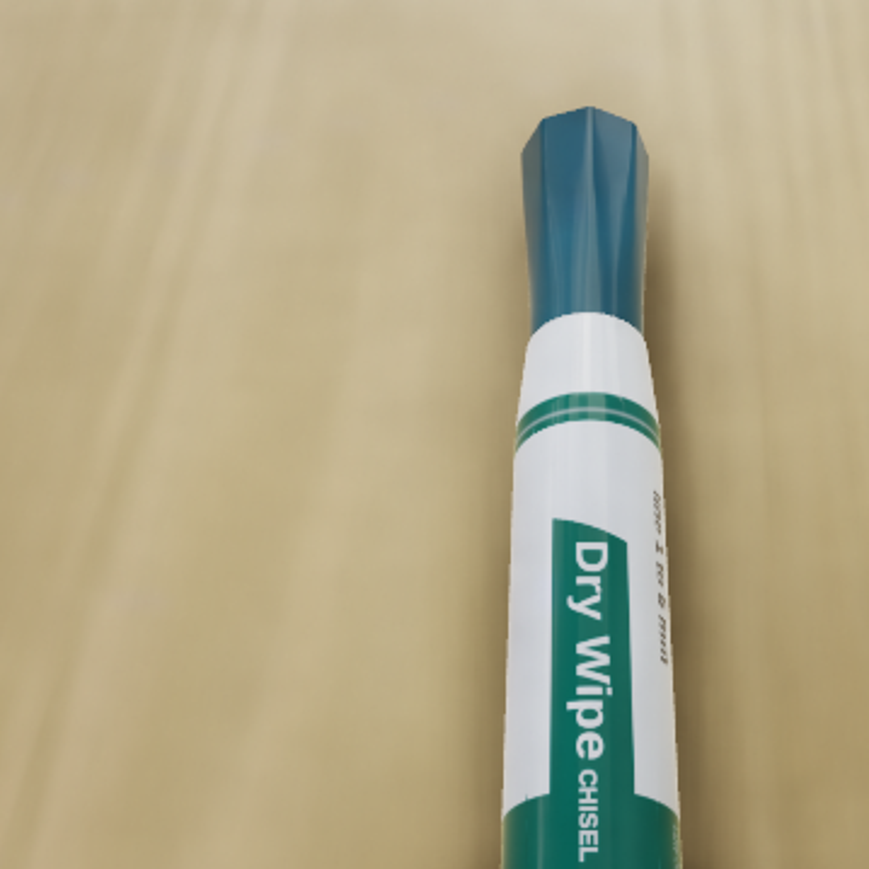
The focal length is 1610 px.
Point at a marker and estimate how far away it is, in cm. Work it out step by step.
Location: (606, 502)
Opposite edges: (506, 738), (675, 736)
Size in the image = √((675 − 506)² + (738 − 736)²) = 169 px
True size ≈ 1.8 cm
Depth = focal length × true size ÷ size in the image = 1610 × 1.8 ÷ 169 = 17.1 cm
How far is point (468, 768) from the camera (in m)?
0.186
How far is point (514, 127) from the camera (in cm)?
23.5
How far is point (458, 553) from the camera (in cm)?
20.0
